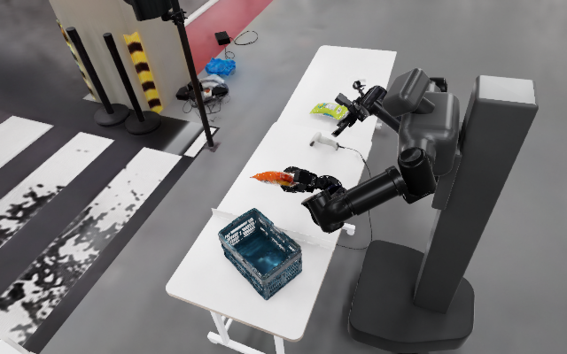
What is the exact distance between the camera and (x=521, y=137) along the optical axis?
1128 millimetres

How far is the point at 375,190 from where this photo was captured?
113.0 centimetres

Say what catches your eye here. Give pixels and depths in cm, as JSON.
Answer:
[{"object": "white divider strip", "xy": [331, 246], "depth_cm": 167.4}, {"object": "green snack bag", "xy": [338, 111], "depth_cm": 233.7}, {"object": "white barcode scanner", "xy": [316, 138], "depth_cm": 211.1}, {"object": "dark teal crate", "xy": [269, 275], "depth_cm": 142.9}, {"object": "orange snack bag", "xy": [273, 177], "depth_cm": 165.7}]

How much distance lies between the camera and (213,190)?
9.886ft

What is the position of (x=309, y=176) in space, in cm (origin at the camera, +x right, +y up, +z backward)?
(10.2, 0.2, -150.8)

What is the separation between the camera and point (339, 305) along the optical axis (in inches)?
89.98

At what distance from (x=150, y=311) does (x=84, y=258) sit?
67.8cm

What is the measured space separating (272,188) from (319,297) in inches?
32.07

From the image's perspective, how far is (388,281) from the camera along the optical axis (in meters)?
2.075

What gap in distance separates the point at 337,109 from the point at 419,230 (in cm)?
102.7

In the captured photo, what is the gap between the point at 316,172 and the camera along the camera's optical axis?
202.2 centimetres

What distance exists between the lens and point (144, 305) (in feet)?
7.728

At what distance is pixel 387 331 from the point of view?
6.196ft

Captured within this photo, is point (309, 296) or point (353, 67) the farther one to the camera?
point (353, 67)

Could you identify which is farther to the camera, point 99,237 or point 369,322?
point 99,237

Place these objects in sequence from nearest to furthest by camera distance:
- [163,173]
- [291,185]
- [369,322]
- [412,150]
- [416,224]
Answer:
[412,150]
[291,185]
[369,322]
[416,224]
[163,173]

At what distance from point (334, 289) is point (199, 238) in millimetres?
1004

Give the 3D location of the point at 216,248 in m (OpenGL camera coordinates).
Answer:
(-0.299, -0.318, -1.719)
